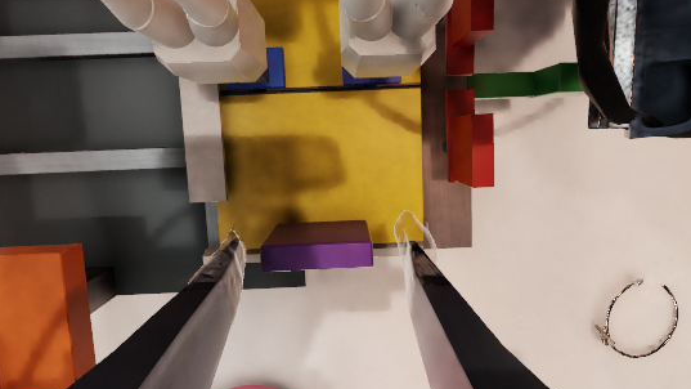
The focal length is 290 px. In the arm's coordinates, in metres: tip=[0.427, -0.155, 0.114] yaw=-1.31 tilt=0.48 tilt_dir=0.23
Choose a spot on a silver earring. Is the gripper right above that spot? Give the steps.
Silver earring: pixel (606, 336)
Spot straight below the gripper: (326, 223)
Offset right in the image ≈ 0.172 m
Offset up in the image ≈ -0.093 m
Image right, in the arm's axes = (cos(yaw), sin(yaw)) = (cos(-1.31), sin(-1.31)) = (0.258, -0.966)
Image up, in the arm's axes = (-sin(yaw), cos(yaw)) = (0.966, 0.258)
Move = offset right × image right + offset up × image up = 0.172 × (0.258, -0.966) + (-0.093) × (0.966, 0.258) = (-0.045, -0.190) m
Target = tip + move = (0.427, -0.155) + (-0.045, -0.190) = (0.382, -0.345) m
Length of the move = √((-0.045)² + (-0.190)²) = 0.195 m
Lined up (within 0.02 m)? 0.195 ≥ 0.02, so no
